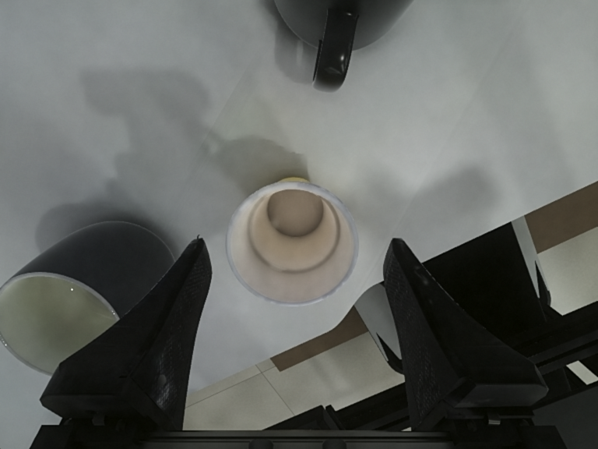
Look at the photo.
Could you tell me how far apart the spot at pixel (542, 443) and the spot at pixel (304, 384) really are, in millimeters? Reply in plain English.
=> Estimated: 1273 mm.
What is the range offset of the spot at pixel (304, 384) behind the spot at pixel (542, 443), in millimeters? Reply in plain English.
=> by 1136 mm
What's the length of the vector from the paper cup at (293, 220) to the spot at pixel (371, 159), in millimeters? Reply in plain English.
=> Looks like 78 mm.
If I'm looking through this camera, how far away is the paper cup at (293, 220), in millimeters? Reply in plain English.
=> Estimated at 248 mm.
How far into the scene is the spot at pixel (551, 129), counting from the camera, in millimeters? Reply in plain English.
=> About 237 mm.
